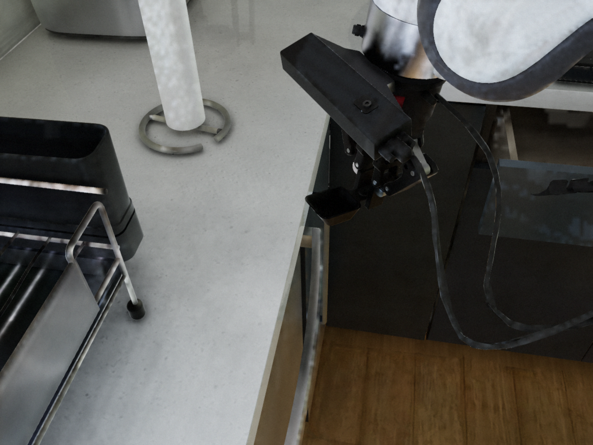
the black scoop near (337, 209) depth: 23.6 inches
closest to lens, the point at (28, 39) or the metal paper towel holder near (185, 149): the metal paper towel holder near (185, 149)
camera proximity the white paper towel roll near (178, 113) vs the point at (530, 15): the point at (530, 15)
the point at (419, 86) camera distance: 18.0 inches
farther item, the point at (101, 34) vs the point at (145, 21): the point at (101, 34)
